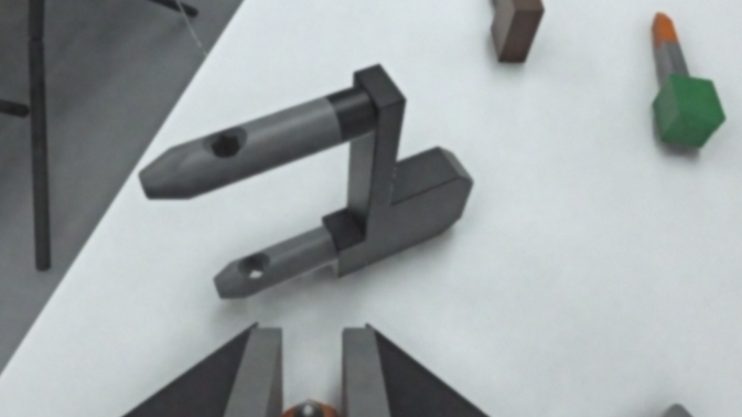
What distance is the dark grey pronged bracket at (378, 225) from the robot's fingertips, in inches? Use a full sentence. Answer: The separation between the fingertips and the dark grey pronged bracket at (378, 225) measures 1.5 inches.
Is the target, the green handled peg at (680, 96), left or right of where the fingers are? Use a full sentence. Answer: Relative to my fingers, the green handled peg at (680, 96) is on my right.
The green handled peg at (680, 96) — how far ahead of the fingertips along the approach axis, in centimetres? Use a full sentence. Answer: Measured along the approach axis, the fingertips are short of the green handled peg at (680, 96) by 5.4 centimetres.
